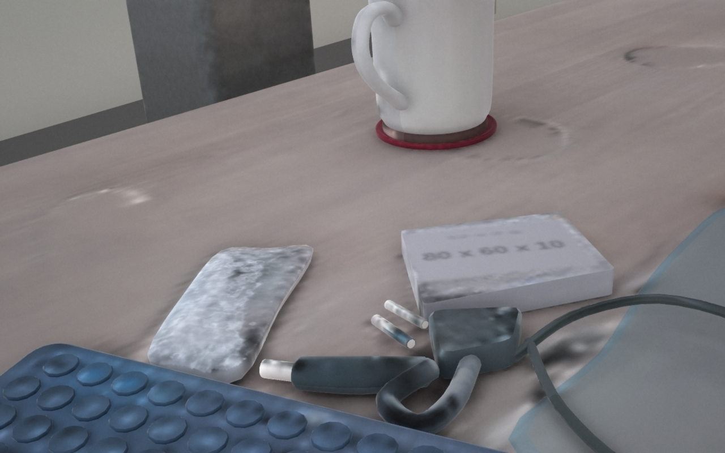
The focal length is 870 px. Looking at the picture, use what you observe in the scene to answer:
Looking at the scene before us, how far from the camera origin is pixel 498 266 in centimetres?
41.0

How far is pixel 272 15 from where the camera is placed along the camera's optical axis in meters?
0.845

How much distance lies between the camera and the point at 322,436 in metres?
0.303

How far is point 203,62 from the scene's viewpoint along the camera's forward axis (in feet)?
2.670

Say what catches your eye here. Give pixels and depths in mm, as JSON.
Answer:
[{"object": "white rectangular block", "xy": [572, 272], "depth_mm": 400}, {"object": "pale grey packet", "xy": [197, 337], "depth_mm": 376}, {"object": "red round coaster", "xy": [446, 146], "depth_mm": 594}, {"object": "white mug", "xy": [448, 95], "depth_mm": 578}]

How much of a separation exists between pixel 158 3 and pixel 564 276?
1.875 feet

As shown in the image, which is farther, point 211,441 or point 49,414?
point 49,414

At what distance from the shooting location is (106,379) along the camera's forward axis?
34.4 cm

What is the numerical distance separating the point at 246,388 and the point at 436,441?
7.9 centimetres

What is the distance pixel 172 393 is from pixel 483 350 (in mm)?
123

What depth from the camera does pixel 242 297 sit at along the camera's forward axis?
1.334ft

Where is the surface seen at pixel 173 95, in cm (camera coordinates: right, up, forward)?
(-18.9, 13.1, 86.8)

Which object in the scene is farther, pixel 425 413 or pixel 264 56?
pixel 264 56

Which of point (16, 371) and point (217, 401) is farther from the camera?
point (16, 371)

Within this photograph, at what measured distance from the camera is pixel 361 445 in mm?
297

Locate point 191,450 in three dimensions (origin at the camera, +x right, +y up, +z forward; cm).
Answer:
(-5.9, -7.8, 30.3)

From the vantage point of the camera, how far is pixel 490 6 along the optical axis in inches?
22.57

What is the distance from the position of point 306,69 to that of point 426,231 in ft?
1.581
